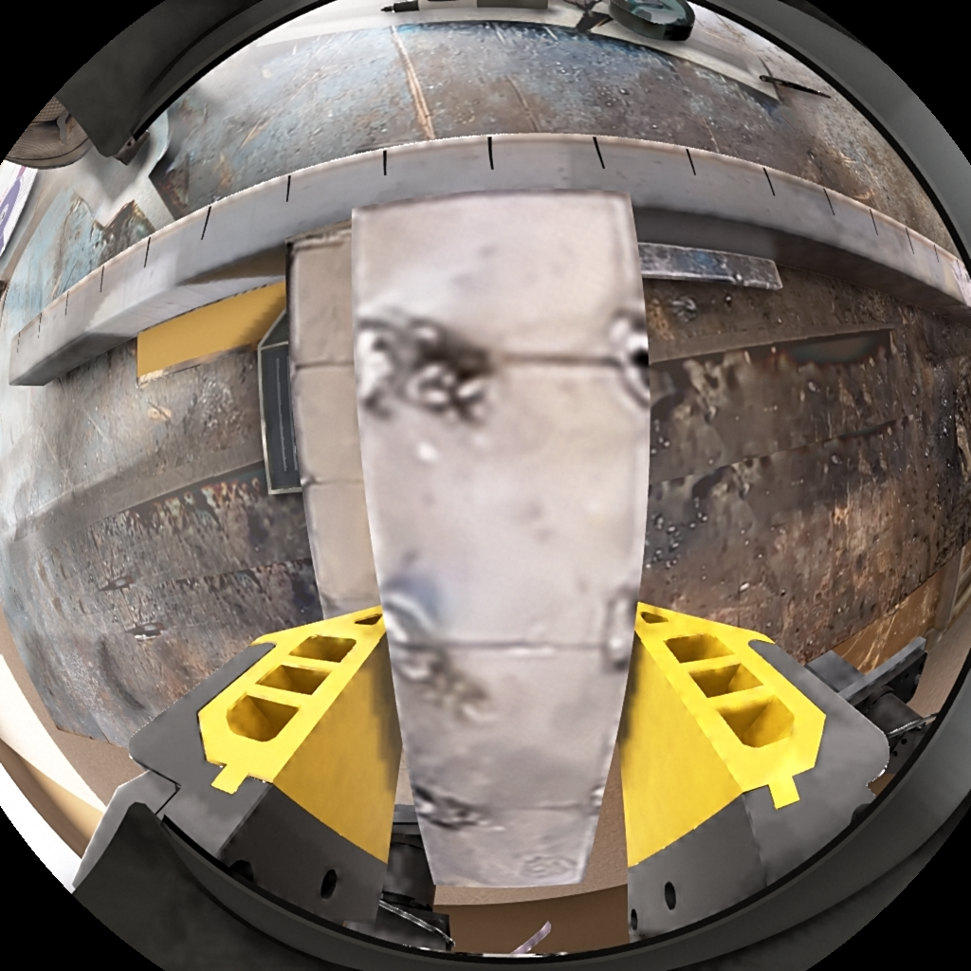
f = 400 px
[request] The grey rectangular beam at (682,185): how far in front of the fingers, along the direction the hand points? Tell me briefly.
[reply] 5.3 inches more.
[request] Compute the left/right, up/down and forward/back components of the move to the grey flat bar at (732,267), in the hand frame. Tell me briefly.
[reply] The fingertips need to go 5.3 inches to the right, 4.0 inches up and 6.4 inches forward.
[request] Measure how far the grey rectangular beam at (682,185) sits above or below the gripper's centerline in the wrist view. Tell me briefly.
[reply] Around 5.4 inches up, I think.
[request] how far sideways is the grey rectangular beam at (682,185) from the tool tip
Tell me briefly.
[reply] 3.4 inches to the right, more or less.
